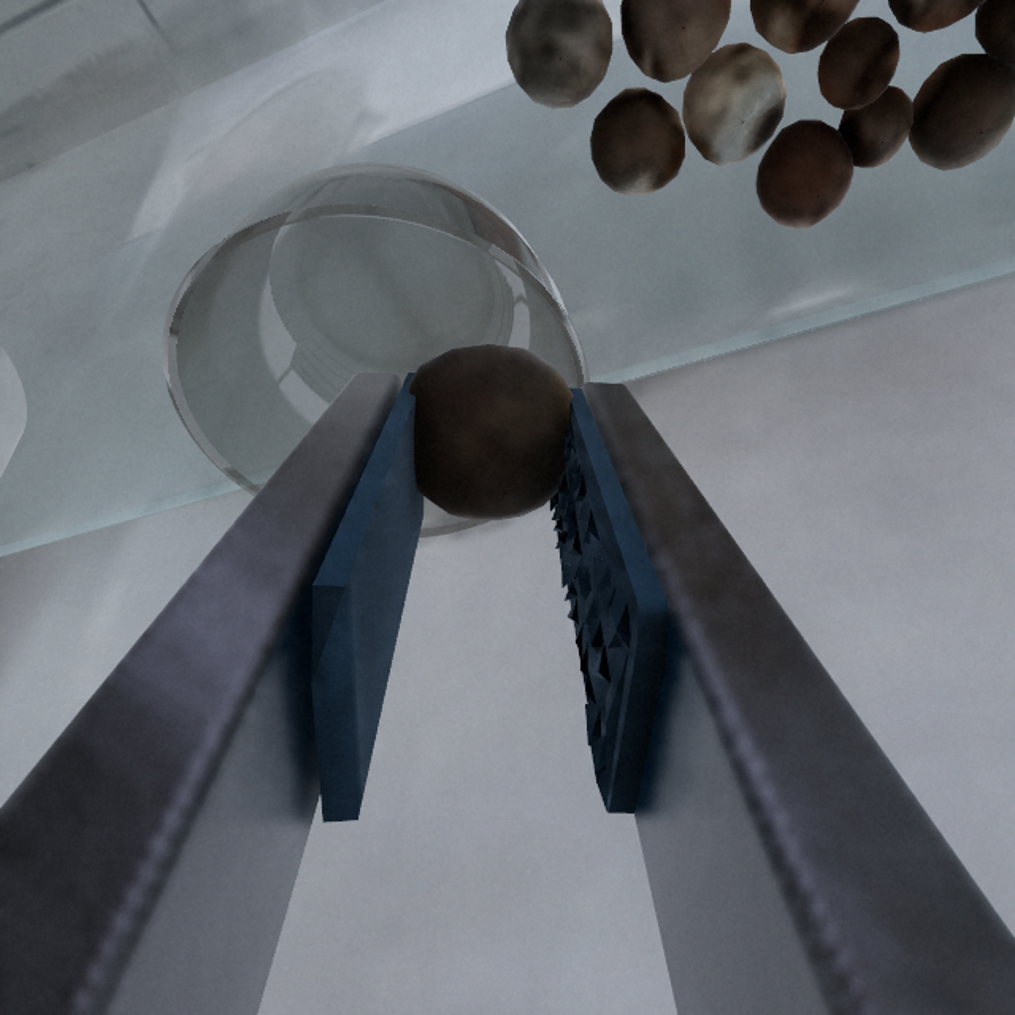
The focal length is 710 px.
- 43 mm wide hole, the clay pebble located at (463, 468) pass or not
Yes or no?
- yes
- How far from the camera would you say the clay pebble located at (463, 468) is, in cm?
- 8.1 cm
